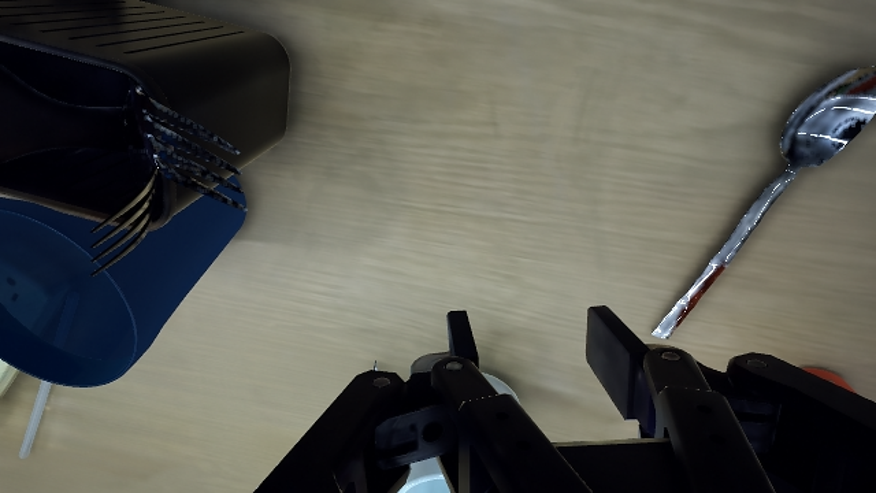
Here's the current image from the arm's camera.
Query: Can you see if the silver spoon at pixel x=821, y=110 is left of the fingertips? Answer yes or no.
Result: No
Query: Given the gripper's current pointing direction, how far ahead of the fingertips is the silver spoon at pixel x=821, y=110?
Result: 7.7cm ahead.
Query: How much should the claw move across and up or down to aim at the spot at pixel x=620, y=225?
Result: Just 7.4cm right and 1.6cm up.
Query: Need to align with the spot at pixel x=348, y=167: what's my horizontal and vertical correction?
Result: 8.1cm left and 4.7cm up.
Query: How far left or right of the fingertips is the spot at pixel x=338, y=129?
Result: Probably 8.5cm left.
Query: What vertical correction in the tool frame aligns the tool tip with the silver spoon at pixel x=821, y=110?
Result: Roughly 7.8cm up.
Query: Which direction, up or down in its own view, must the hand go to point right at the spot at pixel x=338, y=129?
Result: Needs to go up.
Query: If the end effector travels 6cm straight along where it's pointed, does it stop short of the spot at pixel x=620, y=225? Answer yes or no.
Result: Yes
